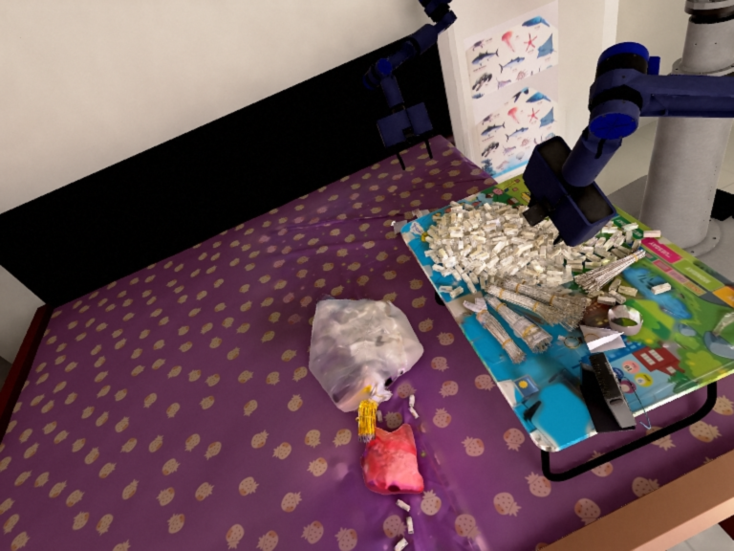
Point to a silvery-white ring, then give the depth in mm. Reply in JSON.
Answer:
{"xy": [614, 312], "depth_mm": 698}

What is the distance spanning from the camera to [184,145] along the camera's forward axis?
65.30 inches

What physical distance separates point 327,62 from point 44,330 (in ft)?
5.139

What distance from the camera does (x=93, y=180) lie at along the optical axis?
1.627m

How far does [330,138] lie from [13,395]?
1492 mm

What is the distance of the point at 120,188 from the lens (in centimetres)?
167.6

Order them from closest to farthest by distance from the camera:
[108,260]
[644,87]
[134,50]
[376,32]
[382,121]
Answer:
[644,87], [382,121], [134,50], [376,32], [108,260]

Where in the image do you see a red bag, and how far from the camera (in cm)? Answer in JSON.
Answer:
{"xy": [399, 467], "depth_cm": 86.8}

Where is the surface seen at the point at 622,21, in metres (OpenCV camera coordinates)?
(1.169, -1.161, 1.956)

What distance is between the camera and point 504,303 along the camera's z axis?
767mm

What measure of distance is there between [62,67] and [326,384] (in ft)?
4.517

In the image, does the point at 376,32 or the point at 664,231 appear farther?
the point at 376,32

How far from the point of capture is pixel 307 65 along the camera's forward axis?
1.649 meters

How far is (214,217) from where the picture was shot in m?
1.863

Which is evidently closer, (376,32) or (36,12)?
(36,12)

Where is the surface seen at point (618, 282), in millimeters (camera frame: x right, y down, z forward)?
(435, 12, 739)

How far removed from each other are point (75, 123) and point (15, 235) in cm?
51.8

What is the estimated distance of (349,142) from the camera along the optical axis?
185.7 centimetres

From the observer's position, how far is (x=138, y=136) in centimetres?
160.7
